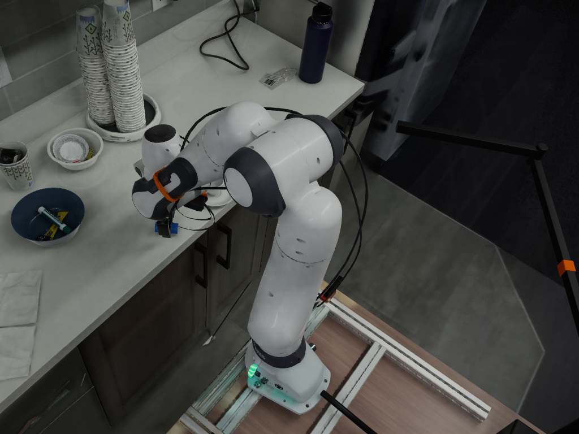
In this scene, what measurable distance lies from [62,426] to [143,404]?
1.802ft

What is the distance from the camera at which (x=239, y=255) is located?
199.8 cm

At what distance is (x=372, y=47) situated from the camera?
1910 millimetres

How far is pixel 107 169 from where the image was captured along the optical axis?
1.585 meters

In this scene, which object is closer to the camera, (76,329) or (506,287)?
(76,329)

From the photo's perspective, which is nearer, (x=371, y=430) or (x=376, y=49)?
(x=371, y=430)

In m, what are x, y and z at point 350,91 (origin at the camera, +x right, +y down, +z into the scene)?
(0.223, -0.463, 1.968)

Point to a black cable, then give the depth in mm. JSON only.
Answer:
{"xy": [223, 34], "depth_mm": 2063}

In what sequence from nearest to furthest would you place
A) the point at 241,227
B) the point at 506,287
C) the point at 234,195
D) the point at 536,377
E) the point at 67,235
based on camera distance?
the point at 234,195
the point at 67,235
the point at 241,227
the point at 536,377
the point at 506,287

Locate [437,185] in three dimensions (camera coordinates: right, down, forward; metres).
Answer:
(0.810, -0.172, 2.930)

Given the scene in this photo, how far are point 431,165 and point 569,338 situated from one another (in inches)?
44.39

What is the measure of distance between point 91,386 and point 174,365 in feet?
2.110

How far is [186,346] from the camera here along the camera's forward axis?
2040 mm

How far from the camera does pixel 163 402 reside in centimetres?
202.4

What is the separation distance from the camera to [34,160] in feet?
5.153

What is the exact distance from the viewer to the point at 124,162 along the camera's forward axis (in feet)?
5.285

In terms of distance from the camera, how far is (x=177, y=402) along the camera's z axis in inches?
79.98

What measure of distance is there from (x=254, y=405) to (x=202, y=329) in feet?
2.689
